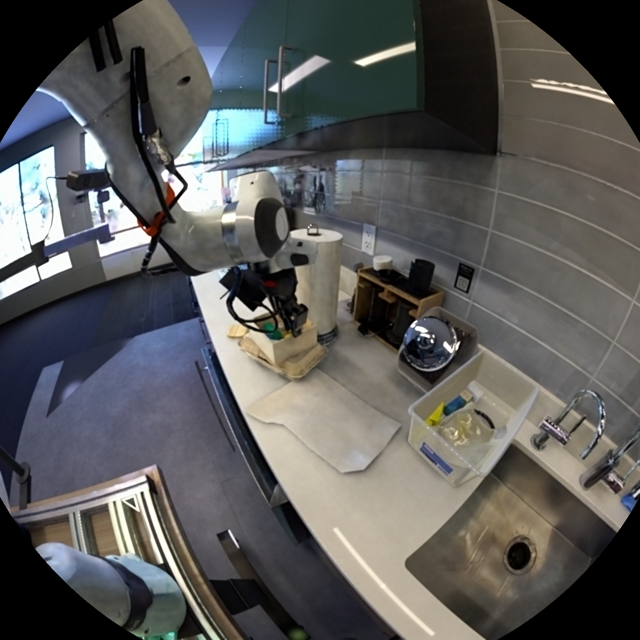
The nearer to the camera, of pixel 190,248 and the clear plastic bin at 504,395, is pixel 190,248.
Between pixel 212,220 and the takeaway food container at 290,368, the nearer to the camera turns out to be pixel 212,220.
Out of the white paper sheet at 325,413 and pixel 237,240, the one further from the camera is the white paper sheet at 325,413.
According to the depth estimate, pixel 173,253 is 30.6 cm from the camera.
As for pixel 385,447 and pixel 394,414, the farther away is pixel 394,414.
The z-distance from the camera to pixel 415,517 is 33.5 cm.
